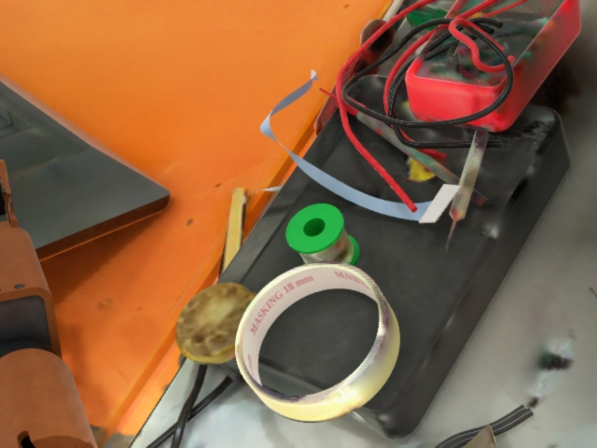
Straight-line distance, the red multimeter @ [490, 86] to the pale blue flat ribbon @ [441, 199] in millimeters? -> 76 millimetres.
i need the depth for the cream masking tape roll @ [315, 275]
In millimeters, please. -> 680 millimetres.
Depth of the pale blue flat ribbon @ [441, 199] from the viewer in millimeters? -> 673 millimetres.
Kindly provide the distance between the green solder wire spool @ [306, 235] and the spot at [69, 447]. In millimeters, please. -> 220 millimetres.
What distance is the red multimeter @ [490, 86] from the camera at in millimeters? -> 697 millimetres.
Please tell me the depth of the green solder wire spool @ [306, 235] as seen from the camera. In millimeters, please. -> 680 millimetres.
Next: depth of the spot at [23, 242] minus depth of the spot at [53, 441]. In millimeters, please. -> 134 millimetres.
Report the depth value at the spot at [144, 216]. In millimeters, please. -> 822 millimetres.
